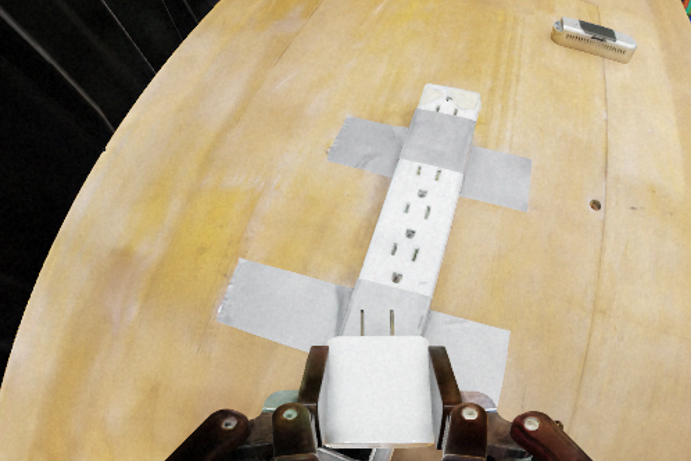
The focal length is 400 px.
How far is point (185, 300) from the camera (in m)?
0.263
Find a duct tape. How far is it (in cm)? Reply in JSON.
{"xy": [487, 172], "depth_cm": 27.1}
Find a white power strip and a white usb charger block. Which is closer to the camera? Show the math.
White power strip: at (415, 185), depth ≈ 24.2 cm
White usb charger block: at (368, 385), depth ≈ 14.5 cm
Compare the depths: 14.5 < 24.2
Closer: white usb charger block
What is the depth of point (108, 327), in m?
0.263
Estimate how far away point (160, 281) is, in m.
0.270
